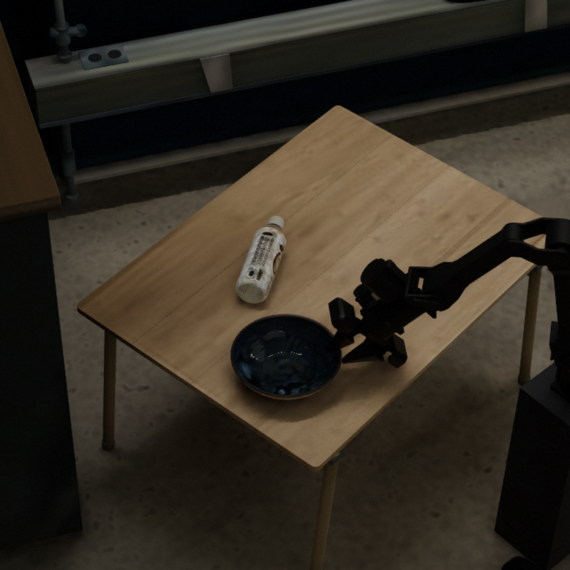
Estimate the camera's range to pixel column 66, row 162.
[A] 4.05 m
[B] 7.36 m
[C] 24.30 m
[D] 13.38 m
[A]
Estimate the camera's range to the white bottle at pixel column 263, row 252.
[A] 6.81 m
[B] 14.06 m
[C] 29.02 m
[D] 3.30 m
[D]
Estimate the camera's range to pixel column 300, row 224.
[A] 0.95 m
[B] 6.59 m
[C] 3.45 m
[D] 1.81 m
[C]
